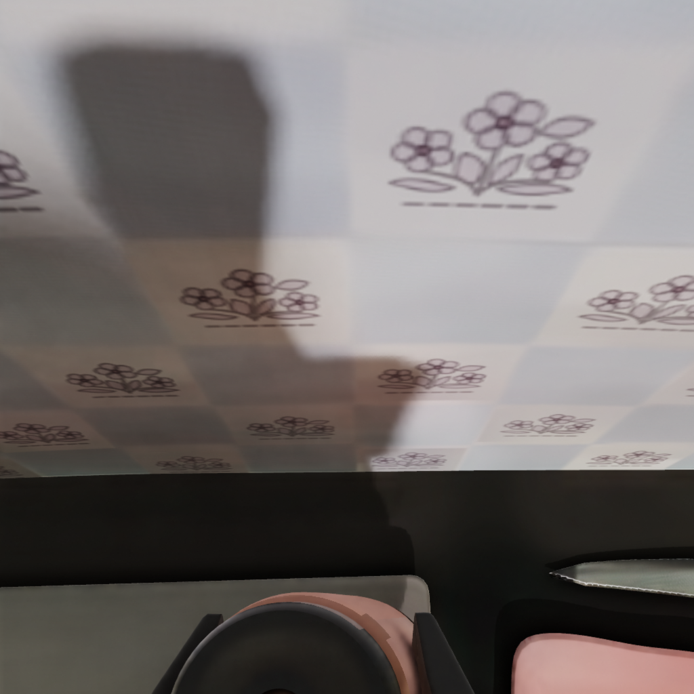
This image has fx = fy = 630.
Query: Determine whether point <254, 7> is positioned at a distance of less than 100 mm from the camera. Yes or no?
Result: Yes
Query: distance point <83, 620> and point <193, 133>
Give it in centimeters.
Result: Close to 20.0 cm.
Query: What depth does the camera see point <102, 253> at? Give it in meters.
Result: That's 0.120 m.
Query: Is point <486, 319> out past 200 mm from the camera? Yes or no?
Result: No
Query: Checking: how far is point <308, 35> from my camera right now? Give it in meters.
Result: Point <308, 35> sits about 0.078 m away.
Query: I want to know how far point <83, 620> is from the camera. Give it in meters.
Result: The depth is 0.227 m.
